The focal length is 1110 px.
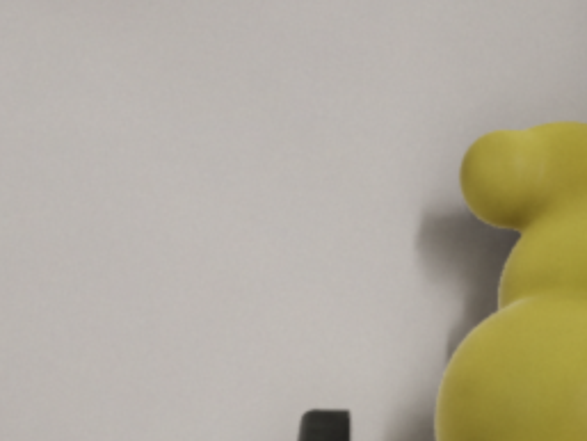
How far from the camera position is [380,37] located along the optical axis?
23.5 cm

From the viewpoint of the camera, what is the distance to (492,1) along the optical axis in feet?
0.801

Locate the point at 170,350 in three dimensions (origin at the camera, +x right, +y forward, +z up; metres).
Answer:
(-0.021, 0.191, -0.022)

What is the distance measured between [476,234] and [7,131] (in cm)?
9.1

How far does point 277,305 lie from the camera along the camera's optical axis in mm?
198

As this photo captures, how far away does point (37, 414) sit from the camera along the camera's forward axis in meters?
0.183

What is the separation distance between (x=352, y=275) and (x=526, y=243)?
36 mm

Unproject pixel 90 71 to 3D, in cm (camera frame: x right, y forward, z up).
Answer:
(-4.1, 22.1, 3.0)

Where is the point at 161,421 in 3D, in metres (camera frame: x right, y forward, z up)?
(-0.022, 0.185, -0.033)

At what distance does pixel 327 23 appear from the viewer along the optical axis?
0.770ft

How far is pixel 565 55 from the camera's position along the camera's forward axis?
0.781ft

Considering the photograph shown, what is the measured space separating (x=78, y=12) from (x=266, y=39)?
0.039 m

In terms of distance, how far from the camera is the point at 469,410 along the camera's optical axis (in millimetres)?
157

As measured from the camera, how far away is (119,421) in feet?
0.603

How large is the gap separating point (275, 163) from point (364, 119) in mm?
22

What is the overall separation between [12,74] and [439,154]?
86 mm

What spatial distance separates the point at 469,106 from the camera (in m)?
0.228

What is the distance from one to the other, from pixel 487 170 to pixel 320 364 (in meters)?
0.044
